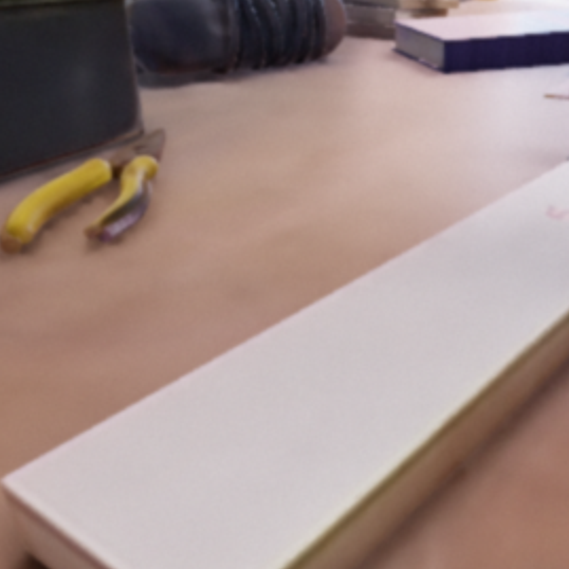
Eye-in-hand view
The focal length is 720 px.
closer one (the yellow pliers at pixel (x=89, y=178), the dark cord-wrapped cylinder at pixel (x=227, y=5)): yellow pliers
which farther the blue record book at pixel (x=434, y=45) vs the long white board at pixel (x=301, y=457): blue record book
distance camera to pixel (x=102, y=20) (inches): 17.7
